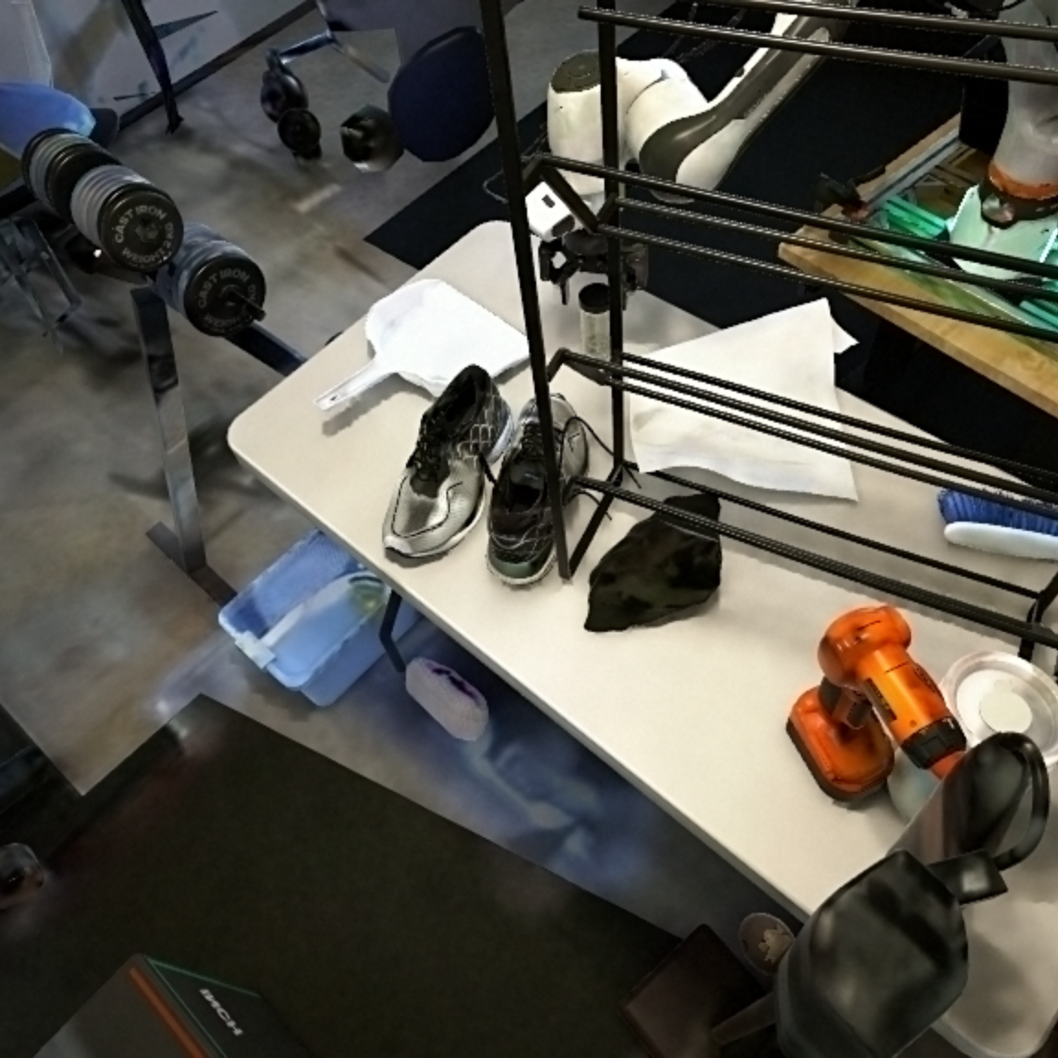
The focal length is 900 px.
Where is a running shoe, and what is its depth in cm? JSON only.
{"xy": [434, 482], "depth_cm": 115.3}
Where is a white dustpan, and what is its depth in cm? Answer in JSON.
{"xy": [412, 320], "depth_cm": 141.1}
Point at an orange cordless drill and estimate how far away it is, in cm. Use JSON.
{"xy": [834, 731], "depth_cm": 91.4}
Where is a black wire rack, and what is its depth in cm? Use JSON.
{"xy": [502, 72], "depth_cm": 57.7}
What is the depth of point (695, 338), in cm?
132.8
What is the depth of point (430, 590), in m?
1.142
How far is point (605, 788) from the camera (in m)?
1.838
